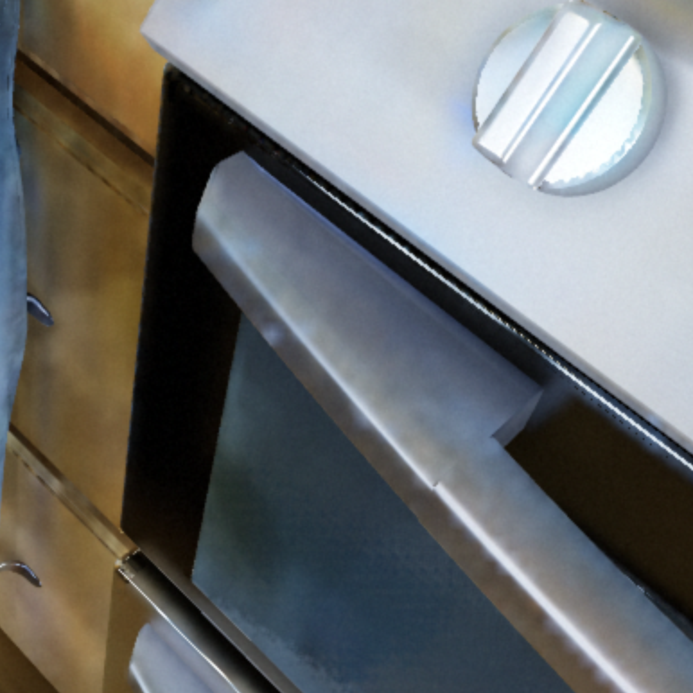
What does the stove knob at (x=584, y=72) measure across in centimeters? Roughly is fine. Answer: 4
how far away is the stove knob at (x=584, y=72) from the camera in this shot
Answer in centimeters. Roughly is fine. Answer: 25
